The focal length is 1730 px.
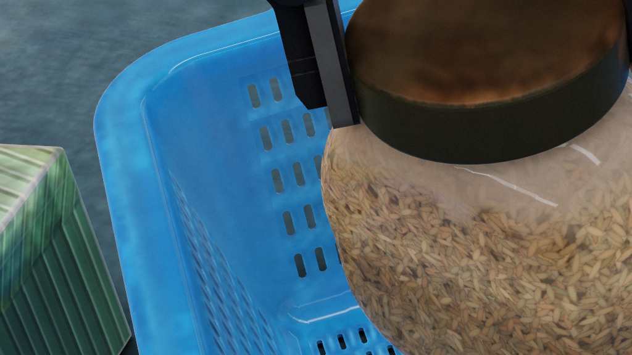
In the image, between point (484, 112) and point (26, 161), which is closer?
point (484, 112)

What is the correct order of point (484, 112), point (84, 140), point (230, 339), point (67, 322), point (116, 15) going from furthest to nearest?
point (116, 15) → point (84, 140) → point (67, 322) → point (230, 339) → point (484, 112)

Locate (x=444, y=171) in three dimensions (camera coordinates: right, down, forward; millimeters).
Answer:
(29, -1, 395)

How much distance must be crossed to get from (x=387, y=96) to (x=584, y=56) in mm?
45

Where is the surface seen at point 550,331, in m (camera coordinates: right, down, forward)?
(0.055, 0.036, 0.406)

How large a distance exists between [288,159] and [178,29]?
0.668 ft

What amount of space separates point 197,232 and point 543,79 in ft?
0.617

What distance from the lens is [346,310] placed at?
0.610 m

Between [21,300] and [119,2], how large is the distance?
0.272 metres

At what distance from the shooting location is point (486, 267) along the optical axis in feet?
1.331

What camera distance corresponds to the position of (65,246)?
0.578 metres

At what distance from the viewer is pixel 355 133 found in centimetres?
41.6

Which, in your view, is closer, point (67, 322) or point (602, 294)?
point (602, 294)

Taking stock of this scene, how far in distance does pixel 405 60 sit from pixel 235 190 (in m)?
0.199

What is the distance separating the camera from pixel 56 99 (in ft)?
2.464

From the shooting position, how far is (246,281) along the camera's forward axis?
59.1cm

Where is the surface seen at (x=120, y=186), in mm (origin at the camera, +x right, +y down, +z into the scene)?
(-58, 3, 518)

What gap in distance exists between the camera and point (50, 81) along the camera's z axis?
762 millimetres

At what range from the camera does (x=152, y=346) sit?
0.462m

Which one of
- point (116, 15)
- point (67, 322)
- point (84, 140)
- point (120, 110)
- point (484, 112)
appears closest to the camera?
point (484, 112)

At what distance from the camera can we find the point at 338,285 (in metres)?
0.611

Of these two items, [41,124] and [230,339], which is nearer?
[230,339]

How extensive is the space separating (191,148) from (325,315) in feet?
0.270
